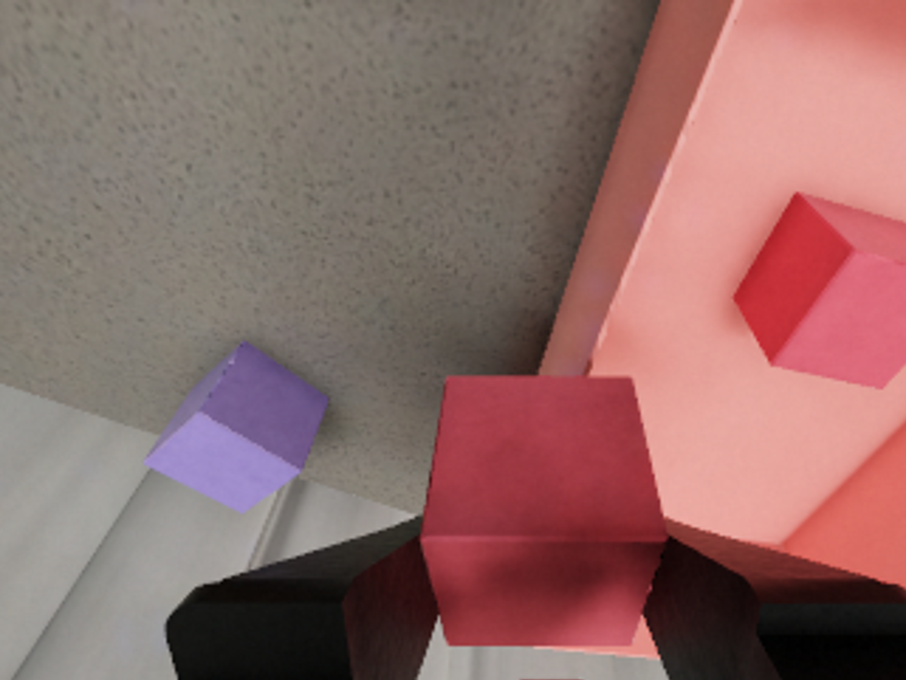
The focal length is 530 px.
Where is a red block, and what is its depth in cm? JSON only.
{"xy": [526, 548], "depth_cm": 11.8}
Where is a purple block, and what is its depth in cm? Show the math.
Position in the image: (275, 419)
Edges: (203, 493), (288, 369)
Apparent size = √((288 − 203)² + (493 − 369)²) = 150 px
Real size ≈ 7.8 cm
Distance from the camera = focal length × real size ÷ apparent size = 530 × 7.8 ÷ 150 = 27.6 cm
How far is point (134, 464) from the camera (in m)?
0.353
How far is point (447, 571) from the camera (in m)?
0.125
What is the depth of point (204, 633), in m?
0.085
